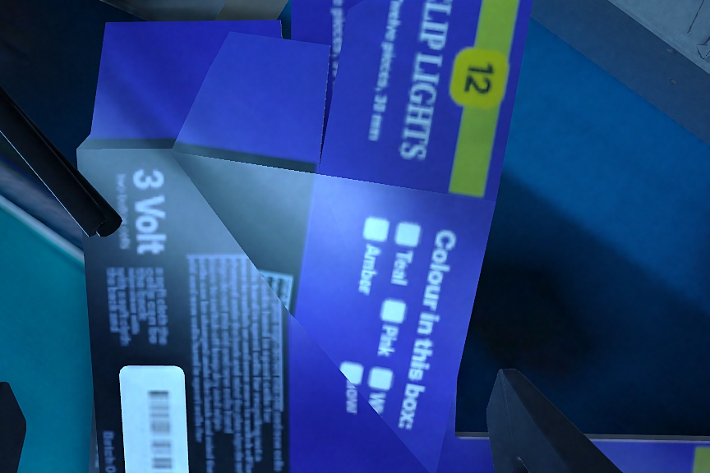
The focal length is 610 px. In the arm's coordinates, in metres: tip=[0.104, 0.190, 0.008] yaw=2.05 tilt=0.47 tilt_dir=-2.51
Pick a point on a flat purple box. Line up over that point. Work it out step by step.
Flat purple box: at (397, 130)
Going straight down, the gripper lands at: (262, 365)
Error right in the picture ≈ 0.026 m
Error up in the picture ≈ 0.048 m
Picture right, in the arm's axes = (cos(yaw), sin(yaw)) = (cos(2.05), sin(2.05)) = (-0.461, 0.887)
Picture up, in the arm's axes = (-sin(yaw), cos(yaw)) = (-0.887, -0.461)
Move = error right × picture right + error up × picture up = 0.026 × (-0.461, 0.887) + 0.048 × (-0.887, -0.461) = (-0.055, 0.001) m
New position = tip + move = (0.104, 0.190) + (-0.055, 0.001) = (0.049, 0.191) m
Distance to move = √((-0.055)² + 0.001²) = 0.055 m
Lined up before moving (within 0.02 m)? 0.055 ≥ 0.02, so no
